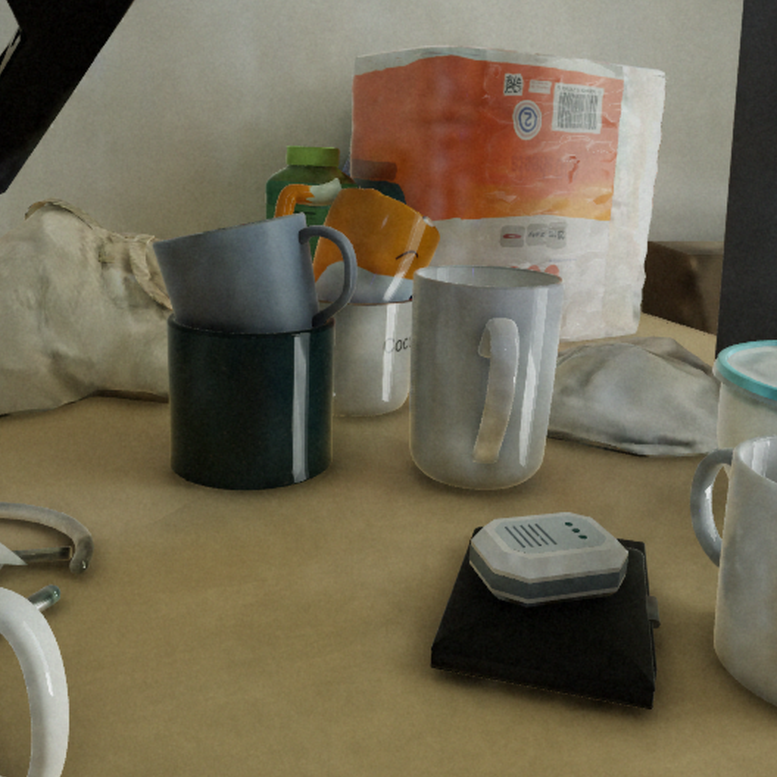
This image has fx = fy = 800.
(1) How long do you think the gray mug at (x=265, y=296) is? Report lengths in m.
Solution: My estimate is 0.106 m.
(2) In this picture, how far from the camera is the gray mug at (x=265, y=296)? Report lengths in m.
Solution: It's 0.436 m away.
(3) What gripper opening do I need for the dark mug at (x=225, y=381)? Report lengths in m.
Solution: Roughly 0.093 m.
